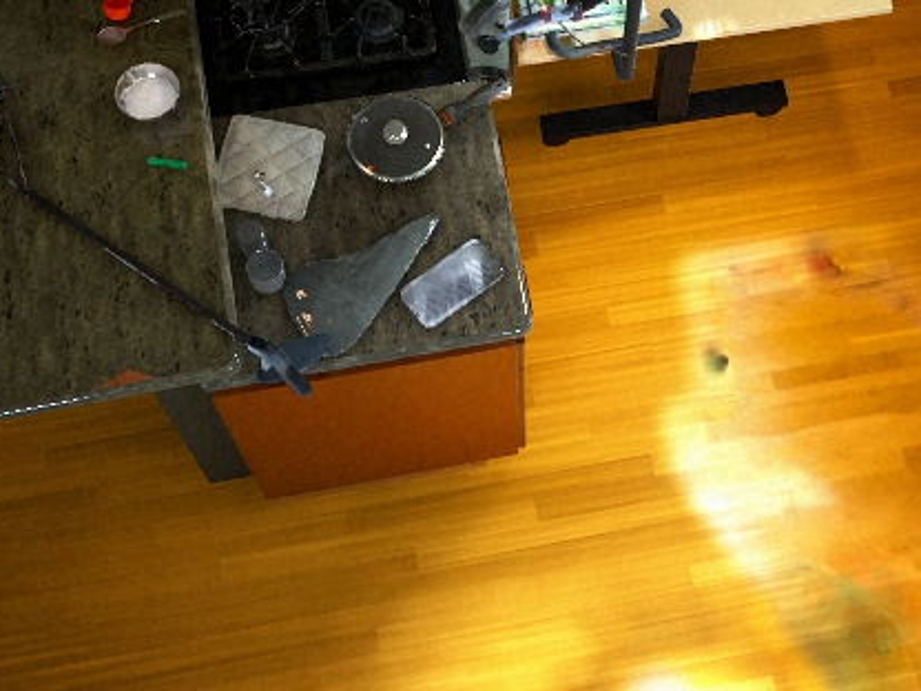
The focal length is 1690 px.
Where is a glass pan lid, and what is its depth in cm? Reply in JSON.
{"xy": [404, 127], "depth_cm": 340.3}
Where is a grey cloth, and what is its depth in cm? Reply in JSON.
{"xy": [324, 289], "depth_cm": 330.5}
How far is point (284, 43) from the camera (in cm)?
350.1
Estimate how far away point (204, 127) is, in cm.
328.0
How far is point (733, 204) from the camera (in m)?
4.479
